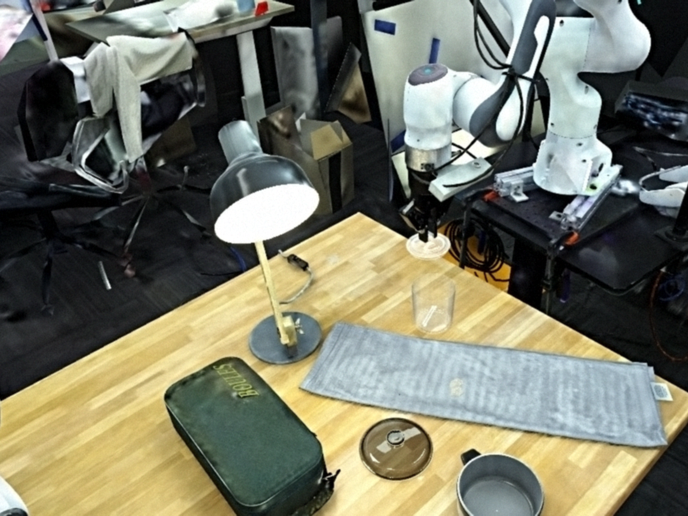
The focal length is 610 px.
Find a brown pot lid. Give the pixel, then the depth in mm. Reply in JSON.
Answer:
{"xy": [412, 450], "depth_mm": 1000}

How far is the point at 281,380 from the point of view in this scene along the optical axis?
3.843 ft

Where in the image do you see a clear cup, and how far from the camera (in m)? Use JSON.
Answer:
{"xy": [437, 314], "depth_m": 1.200}

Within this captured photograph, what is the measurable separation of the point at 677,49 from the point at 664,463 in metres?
1.24

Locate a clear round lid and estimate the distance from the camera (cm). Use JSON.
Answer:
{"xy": [441, 248], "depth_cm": 126.1}

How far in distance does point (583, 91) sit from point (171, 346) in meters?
1.04

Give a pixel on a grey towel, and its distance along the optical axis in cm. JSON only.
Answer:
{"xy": [495, 394], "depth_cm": 109.6}

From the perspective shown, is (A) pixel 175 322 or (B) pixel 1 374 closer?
(A) pixel 175 322

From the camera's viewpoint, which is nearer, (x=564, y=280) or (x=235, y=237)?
(x=235, y=237)

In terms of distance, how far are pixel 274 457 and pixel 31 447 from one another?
0.46 m

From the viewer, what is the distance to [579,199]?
1436 mm

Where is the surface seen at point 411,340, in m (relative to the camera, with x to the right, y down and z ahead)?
(0.136, 0.166, 1.222)

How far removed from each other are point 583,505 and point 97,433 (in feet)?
2.71

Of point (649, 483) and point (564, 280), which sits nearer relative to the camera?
point (564, 280)

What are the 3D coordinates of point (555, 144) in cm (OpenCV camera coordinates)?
(49.4, -26.5, 141.1)

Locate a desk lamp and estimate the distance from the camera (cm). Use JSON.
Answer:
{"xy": [267, 211], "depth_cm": 96.2}

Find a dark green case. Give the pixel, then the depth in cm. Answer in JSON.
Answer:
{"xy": [260, 437], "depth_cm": 97.8}

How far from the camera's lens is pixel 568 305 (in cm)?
237.0

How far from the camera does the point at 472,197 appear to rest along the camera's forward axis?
152.3 centimetres

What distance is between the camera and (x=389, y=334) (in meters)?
1.24

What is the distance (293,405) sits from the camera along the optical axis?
1.12 meters

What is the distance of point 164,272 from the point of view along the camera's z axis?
273.3cm

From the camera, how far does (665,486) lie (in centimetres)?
172.5
